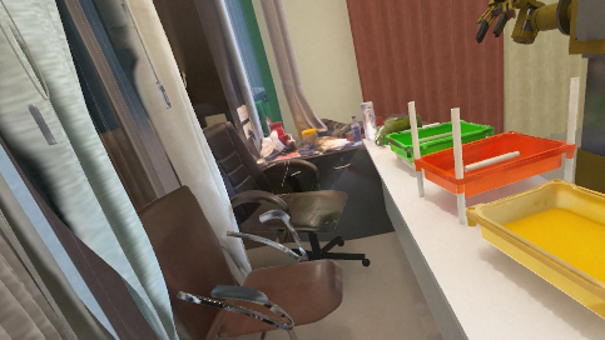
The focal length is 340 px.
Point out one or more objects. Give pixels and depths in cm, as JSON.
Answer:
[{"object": "yellow tray", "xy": [595, 250], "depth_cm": 64.9}, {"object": "orange tray", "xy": [532, 159], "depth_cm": 98.0}, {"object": "white tube", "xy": [573, 89], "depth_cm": 95.2}]

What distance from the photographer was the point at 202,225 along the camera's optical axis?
1.515 metres

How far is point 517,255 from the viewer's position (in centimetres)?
68.1

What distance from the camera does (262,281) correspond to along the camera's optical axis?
1.474 metres

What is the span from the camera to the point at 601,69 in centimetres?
112.9

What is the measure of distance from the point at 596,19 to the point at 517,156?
1.739ft

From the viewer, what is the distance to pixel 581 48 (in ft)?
3.932

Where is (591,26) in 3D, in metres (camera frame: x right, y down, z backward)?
(1.033, -0.510, -1.135)

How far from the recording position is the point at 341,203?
205.8 centimetres

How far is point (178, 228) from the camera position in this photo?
1.401 meters

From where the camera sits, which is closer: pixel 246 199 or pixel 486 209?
pixel 486 209

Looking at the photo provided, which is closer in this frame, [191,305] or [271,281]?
[191,305]

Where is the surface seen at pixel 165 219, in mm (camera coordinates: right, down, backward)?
(-509, 202, -1365)

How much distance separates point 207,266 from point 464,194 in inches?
42.05

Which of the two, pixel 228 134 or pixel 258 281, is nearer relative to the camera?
pixel 258 281

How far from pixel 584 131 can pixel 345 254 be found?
1.415 m

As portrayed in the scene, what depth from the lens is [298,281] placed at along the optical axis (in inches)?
55.65

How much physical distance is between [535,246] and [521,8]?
1.359 m
